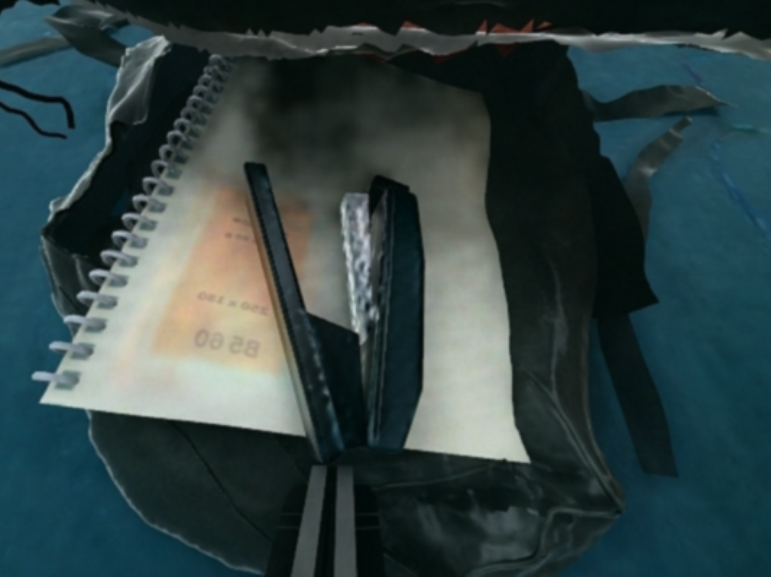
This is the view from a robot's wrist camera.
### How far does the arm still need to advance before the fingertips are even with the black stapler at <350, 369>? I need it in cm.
1.2 cm

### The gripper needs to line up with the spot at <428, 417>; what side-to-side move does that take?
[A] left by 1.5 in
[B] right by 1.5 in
B

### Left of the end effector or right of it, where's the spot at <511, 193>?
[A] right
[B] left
A

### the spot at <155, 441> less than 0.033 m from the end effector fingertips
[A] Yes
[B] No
B

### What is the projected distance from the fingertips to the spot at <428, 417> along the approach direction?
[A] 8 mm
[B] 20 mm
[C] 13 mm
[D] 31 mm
D

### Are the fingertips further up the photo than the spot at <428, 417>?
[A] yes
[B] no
B

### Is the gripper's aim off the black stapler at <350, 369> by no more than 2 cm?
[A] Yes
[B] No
B

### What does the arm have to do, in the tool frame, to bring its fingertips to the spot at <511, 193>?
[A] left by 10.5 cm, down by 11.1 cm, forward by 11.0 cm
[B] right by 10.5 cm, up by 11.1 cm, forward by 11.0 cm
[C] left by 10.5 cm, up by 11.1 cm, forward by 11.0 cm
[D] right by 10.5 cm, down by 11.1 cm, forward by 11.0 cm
B

